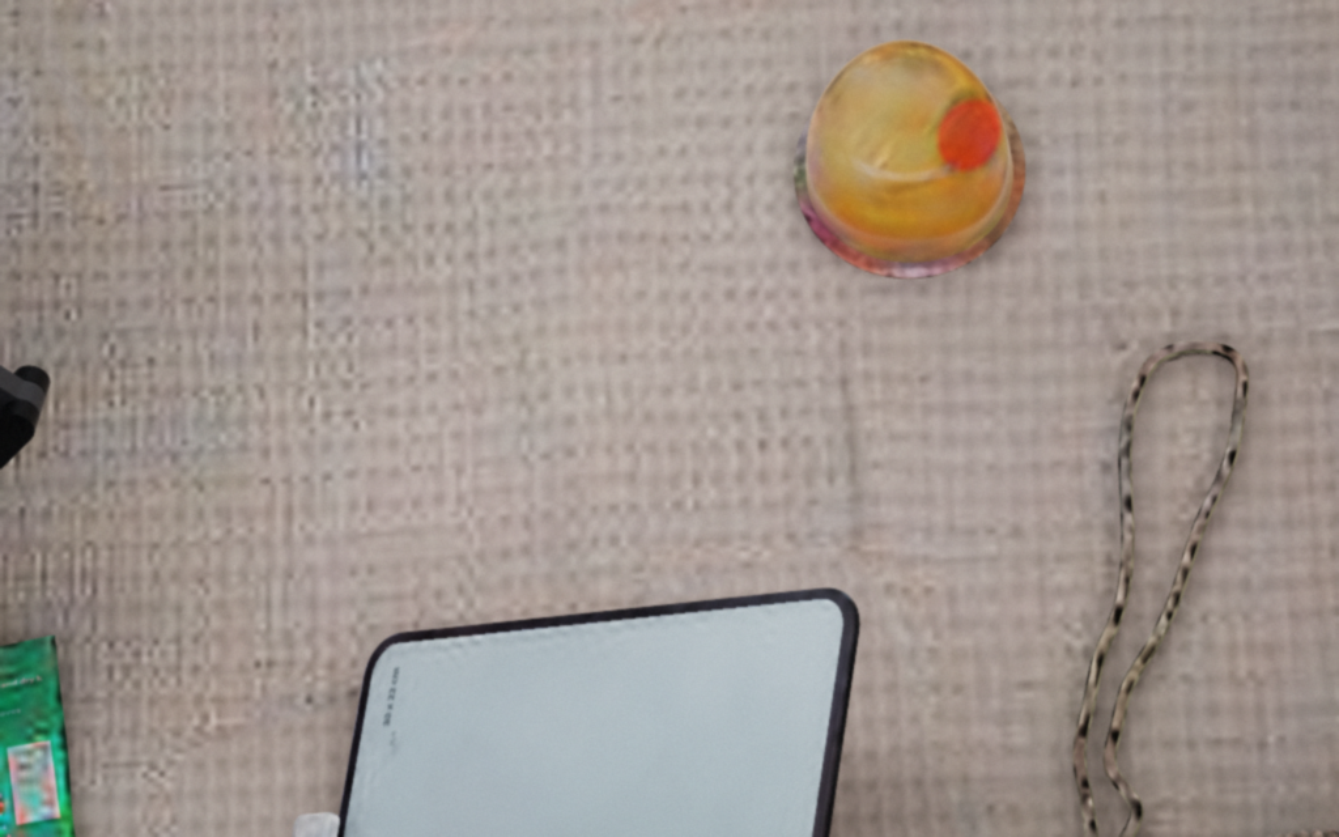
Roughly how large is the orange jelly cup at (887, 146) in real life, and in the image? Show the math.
Actual size ≈ 8.4 cm
Endpoints: (827, 86), (989, 248)
Size in the image = sqrt((989 - 827)^2 + (248 - 86)^2) = 229 px
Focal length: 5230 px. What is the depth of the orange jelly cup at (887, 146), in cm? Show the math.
Distance from the camera = focal length * actual size / size in the image = 5230 * 8.4 / 229 = 191.8 cm
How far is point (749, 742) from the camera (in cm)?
166.2
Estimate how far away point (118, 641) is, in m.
1.84
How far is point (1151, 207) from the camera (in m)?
1.87
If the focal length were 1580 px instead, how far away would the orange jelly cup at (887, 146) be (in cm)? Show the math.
Distance from the camera = focal length * actual size / size in the image = 1580 * 8.4 / 229 = 58.0 cm
